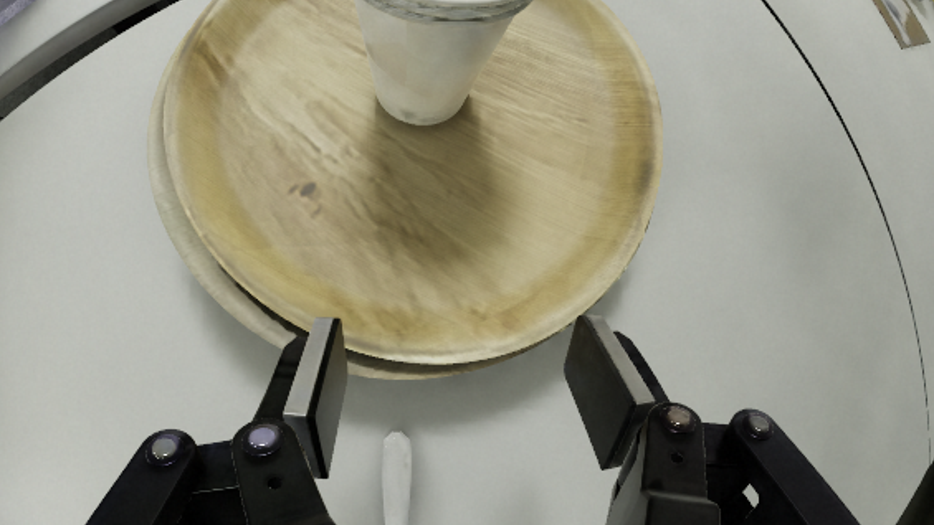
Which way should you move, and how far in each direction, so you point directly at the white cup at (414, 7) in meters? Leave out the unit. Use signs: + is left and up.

[0.012, 0.087]

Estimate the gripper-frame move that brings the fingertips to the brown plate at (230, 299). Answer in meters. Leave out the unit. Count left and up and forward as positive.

[0.087, -0.018, 0.043]

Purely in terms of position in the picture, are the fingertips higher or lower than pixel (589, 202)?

lower

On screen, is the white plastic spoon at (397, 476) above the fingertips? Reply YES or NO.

NO

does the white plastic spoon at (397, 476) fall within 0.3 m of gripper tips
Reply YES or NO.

YES

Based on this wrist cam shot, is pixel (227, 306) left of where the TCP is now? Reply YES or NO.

YES

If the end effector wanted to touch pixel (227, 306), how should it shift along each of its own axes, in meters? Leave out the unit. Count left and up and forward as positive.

[0.088, -0.019, 0.041]

